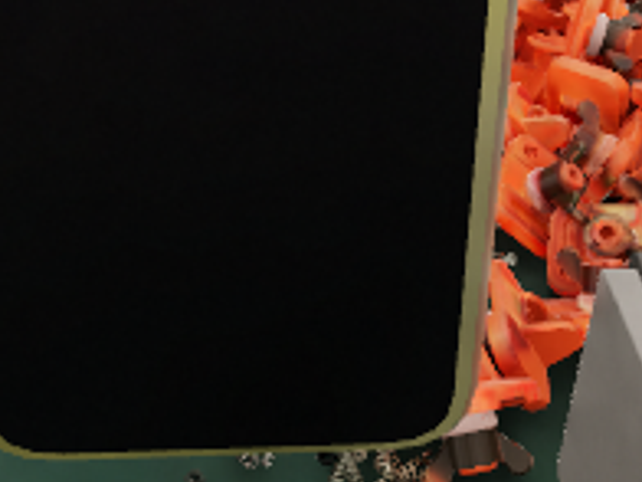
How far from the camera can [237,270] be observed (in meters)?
0.160

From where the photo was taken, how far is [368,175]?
0.151 meters

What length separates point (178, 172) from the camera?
149 millimetres

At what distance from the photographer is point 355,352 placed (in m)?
0.170

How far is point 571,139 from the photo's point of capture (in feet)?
1.237

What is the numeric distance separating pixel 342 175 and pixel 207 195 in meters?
0.017

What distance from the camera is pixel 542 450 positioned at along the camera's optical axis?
0.303 metres

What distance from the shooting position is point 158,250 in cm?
15.7

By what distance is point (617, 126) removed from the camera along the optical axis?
0.391 metres

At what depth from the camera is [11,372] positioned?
0.169m

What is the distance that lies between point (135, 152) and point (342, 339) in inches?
1.62

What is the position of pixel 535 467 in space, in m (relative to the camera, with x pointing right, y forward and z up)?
(0.050, 0.299, -0.053)

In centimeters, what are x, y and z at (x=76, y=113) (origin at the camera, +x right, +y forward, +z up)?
(-2.9, 14.3, 1.5)

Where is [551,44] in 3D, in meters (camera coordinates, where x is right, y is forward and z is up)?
(0.075, 0.405, 0.065)
